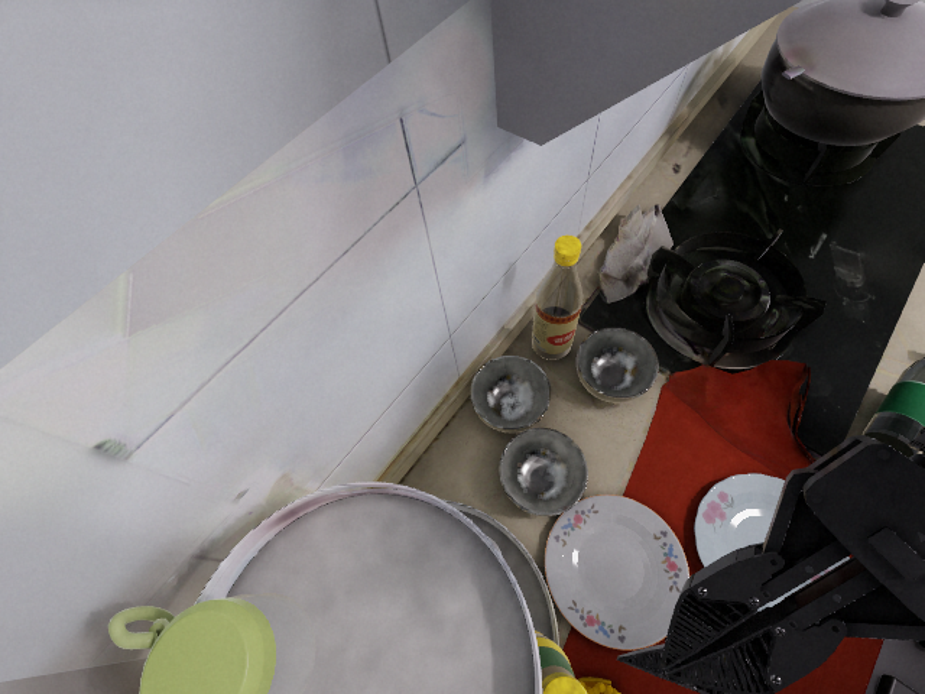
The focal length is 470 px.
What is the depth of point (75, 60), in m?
0.169
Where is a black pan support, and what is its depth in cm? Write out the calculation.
Position in the image: (797, 298)
Endpoints: (664, 316), (794, 265)
Size in pixels = sqrt((794 - 664)^2 + (316 - 265)^2) = 140 px
Actual size: about 20.6 cm
Depth = focal length * actual size / size in pixels = 470 * 20.6 / 140 = 69.2 cm
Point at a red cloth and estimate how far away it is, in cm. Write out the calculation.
Position in the image: (713, 422)
Endpoints: (647, 507), (799, 363)
Size in pixels = sqrt((799 - 647)^2 + (507 - 363)^2) = 209 px
Actual size: about 28.5 cm
Depth = focal length * actual size / size in pixels = 470 * 28.5 / 209 = 64.1 cm
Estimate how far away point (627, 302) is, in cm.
76.2
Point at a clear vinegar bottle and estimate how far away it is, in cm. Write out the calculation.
Position in the image: (558, 298)
Endpoints: (536, 295), (582, 299)
Size in pixels = sqrt((582 - 536)^2 + (299 - 295)^2) = 46 px
Actual size: about 5.8 cm
Depth = focal length * actual size / size in pixels = 470 * 5.8 / 46 = 59.3 cm
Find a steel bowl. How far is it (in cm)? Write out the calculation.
Position in the image: (614, 363)
Endpoints: (577, 365), (658, 365)
Size in pixels = 658 - 577 = 81 px
Actual size: about 11.1 cm
Depth = focal length * actual size / size in pixels = 470 * 11.1 / 81 = 64.4 cm
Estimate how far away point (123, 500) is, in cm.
29.6
